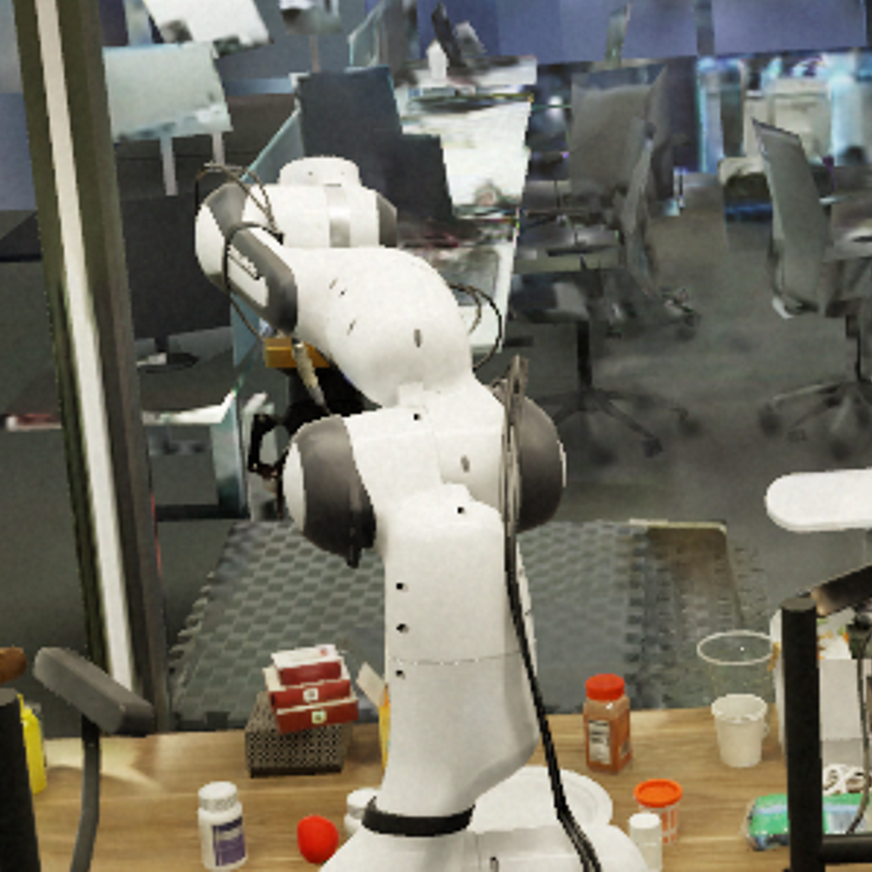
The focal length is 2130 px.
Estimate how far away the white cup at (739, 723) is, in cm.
245.5
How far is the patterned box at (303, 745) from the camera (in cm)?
246.1
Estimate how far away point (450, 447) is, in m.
1.624
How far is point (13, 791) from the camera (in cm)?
139.3
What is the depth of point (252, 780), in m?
2.452
